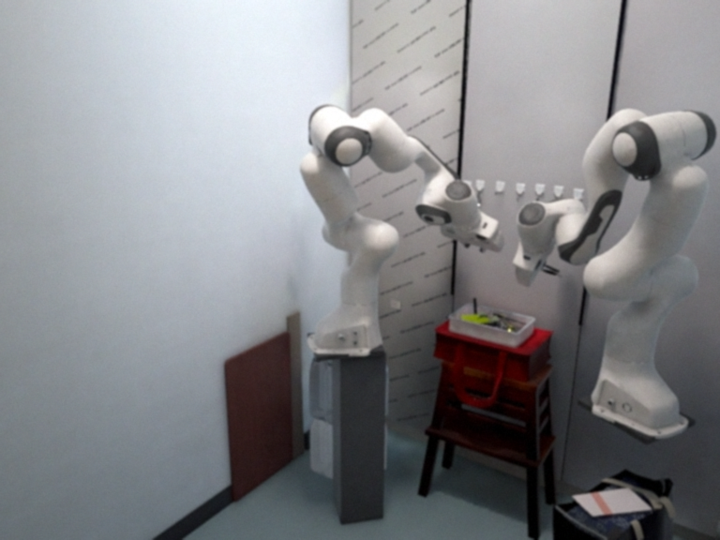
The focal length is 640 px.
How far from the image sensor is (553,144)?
1894 millimetres

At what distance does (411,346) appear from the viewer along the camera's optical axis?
2376 mm

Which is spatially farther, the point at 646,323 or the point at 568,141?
the point at 568,141

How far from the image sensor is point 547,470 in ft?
6.906

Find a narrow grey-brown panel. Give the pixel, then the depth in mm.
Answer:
(295, 323), 2242 mm

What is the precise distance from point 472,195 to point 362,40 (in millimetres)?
776

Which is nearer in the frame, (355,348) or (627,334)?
(627,334)

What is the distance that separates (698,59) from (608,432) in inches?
44.16

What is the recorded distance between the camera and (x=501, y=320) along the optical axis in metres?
2.062

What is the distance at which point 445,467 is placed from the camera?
233.1 centimetres

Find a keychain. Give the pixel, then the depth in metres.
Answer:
(479, 320), 2.034 metres

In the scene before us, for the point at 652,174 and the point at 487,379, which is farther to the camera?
the point at 487,379

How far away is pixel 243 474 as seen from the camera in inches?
84.14

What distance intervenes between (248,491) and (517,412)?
3.110 feet

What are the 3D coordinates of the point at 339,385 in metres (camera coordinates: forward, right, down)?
(1.885, -0.060, 0.342)

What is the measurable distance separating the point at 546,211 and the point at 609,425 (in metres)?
0.805

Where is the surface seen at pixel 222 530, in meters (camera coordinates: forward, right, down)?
(2.011, -0.433, 0.820)

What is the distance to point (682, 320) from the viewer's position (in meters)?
1.806

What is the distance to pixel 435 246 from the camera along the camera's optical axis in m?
2.211

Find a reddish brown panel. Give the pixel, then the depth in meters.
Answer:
(270, 414), 2.200 meters
